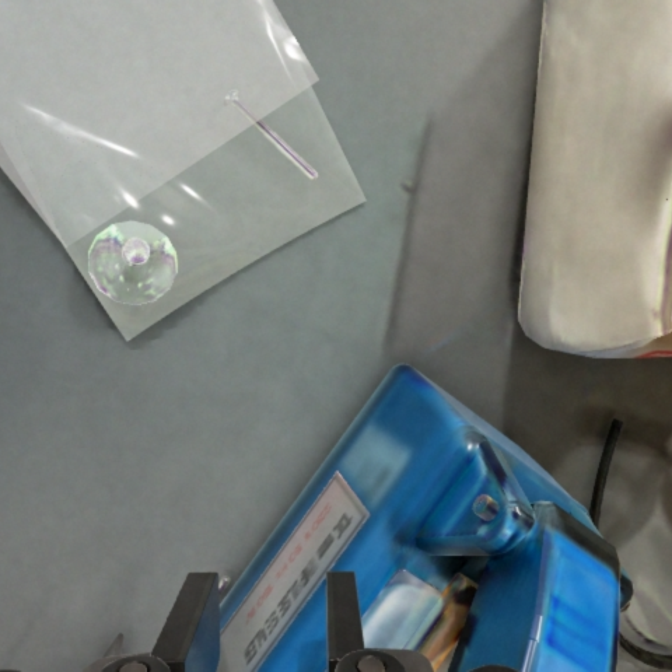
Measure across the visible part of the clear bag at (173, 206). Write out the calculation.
True size ≈ 10.5 cm
Endpoints: (75, 265), (326, 117)
Size in pixels = √((326 - 75)² + (265 - 117)²) = 291 px
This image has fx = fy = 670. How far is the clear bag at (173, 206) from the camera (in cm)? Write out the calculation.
Depth = focal length · true size / size in pixels = 670 · 10.5 / 291 = 24.2 cm
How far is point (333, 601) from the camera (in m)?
0.139
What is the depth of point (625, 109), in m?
0.212
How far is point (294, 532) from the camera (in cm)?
25.6
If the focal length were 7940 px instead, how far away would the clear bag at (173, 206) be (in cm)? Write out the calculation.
Depth = focal length · true size / size in pixels = 7940 · 10.5 / 291 = 286.5 cm
